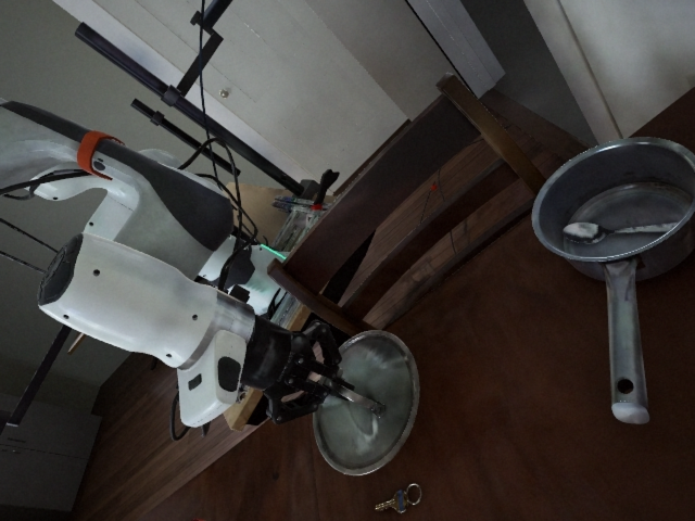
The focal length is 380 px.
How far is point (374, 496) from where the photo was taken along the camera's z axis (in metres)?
0.524

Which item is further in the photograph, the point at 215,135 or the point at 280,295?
the point at 215,135

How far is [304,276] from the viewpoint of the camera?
2.138ft

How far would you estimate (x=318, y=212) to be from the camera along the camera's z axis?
95.7cm

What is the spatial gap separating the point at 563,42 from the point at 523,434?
70.9 cm

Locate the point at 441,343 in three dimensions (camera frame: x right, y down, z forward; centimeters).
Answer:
(14.0, 12.3, 56.6)

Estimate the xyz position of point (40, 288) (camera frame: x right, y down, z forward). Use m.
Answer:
(-0.258, 0.023, 0.320)

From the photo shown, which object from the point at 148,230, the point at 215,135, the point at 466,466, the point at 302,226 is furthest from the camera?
the point at 302,226

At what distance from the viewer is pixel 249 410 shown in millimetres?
849

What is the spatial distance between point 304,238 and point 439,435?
1.188 ft

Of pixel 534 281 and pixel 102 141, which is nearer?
pixel 102 141

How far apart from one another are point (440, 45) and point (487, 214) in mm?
913

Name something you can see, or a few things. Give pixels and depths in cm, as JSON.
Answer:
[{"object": "metal spoon", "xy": [586, 234], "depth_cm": 47.7}, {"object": "chair", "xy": [373, 195], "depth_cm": 61.8}, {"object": "small metal key", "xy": [396, 499], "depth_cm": 49.0}, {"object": "pot", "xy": [654, 168], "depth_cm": 42.7}]

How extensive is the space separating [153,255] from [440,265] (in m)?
1.445

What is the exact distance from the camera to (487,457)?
44.4 centimetres

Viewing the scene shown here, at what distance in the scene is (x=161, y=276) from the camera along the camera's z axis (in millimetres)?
346

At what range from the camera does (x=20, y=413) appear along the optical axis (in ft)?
3.276

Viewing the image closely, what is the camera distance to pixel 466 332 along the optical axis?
1.787 feet
